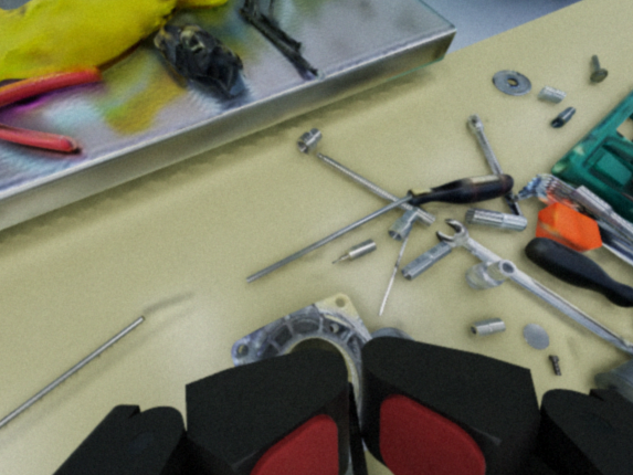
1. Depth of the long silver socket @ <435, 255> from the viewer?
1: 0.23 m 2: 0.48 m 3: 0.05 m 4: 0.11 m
1
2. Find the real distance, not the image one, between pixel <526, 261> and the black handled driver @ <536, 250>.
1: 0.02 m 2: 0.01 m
1
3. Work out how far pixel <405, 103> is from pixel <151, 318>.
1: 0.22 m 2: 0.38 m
2
